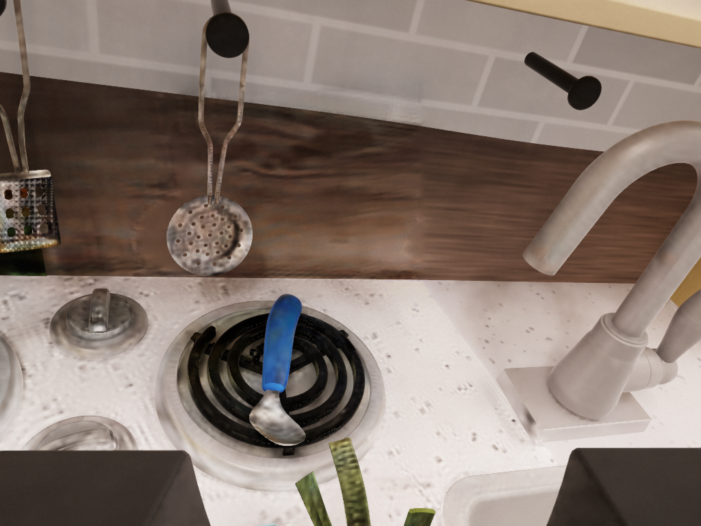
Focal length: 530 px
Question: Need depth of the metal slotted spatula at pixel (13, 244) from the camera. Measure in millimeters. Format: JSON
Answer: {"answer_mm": 272}

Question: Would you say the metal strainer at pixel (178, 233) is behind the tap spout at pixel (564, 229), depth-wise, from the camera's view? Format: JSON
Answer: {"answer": true}

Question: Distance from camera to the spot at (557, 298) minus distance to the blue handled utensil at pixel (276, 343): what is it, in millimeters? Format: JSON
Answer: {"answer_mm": 165}

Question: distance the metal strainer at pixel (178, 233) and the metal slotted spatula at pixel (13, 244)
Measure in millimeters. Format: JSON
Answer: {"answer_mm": 82}

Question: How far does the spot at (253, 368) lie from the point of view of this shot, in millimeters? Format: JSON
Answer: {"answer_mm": 312}

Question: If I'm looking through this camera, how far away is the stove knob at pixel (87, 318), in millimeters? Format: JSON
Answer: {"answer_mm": 311}

